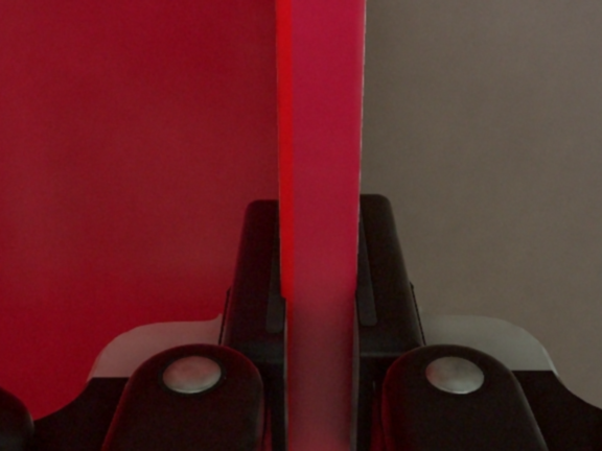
[request] how much further back is the spot at <427, 47> compared to the spot at <54, 118>
(Unit: inches)
[reply] 1.0
[request] how much further back is the spot at <453, 174> compared to the spot at <147, 331>
(Unit: inches)
[reply] 4.2
[request] how much further back is the spot at <424, 48> compared to the spot at <222, 105>
(Unit: inches)
[reply] 1.1
[request] please estimate depth for the spot at <18, 352>
(Unit: inches)
[reply] 6.8
